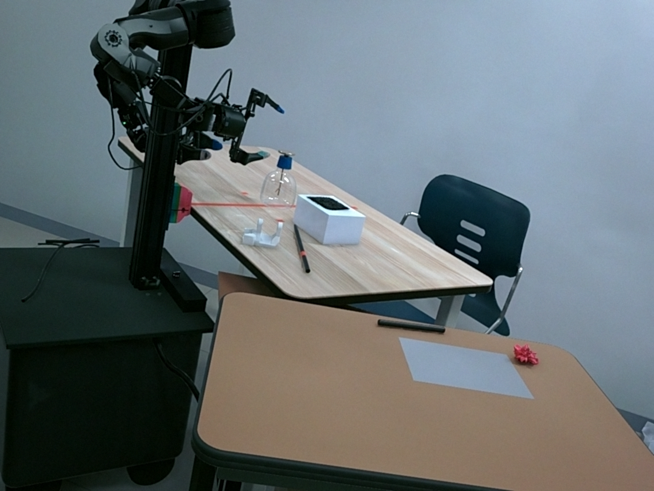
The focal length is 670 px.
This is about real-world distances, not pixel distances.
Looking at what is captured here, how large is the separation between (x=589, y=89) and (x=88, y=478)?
2.002 metres

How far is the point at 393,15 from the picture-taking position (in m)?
2.448

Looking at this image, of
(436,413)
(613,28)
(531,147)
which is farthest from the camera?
(531,147)

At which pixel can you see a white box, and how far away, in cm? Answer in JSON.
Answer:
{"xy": [316, 224], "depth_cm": 166.1}

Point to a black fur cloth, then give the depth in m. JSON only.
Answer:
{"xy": [333, 204], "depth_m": 1.694}

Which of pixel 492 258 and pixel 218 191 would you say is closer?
pixel 218 191

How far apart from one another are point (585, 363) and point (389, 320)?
1625mm

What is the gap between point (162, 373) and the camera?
1.606 m

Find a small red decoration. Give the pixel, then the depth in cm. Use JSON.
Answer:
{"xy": [519, 353], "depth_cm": 122.3}

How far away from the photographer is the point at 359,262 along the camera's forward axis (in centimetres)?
158.0

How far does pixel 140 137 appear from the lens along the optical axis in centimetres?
180.8

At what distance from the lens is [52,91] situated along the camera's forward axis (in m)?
2.962

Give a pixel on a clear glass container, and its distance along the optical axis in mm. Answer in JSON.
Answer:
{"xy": [281, 192], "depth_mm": 1801}

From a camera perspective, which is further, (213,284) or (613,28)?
(213,284)

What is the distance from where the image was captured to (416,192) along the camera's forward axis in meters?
2.596

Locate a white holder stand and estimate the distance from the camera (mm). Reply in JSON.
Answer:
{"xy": [271, 242], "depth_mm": 1536}

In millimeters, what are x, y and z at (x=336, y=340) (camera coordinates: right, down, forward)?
(17, 165, 1155)

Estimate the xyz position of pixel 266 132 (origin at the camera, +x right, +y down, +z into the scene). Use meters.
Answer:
(-0.244, -0.460, 2.714)

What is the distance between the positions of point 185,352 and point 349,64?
54.80 inches

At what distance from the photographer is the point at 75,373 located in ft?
4.880

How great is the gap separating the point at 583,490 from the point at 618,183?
1715 millimetres

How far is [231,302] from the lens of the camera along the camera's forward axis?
1.208 meters
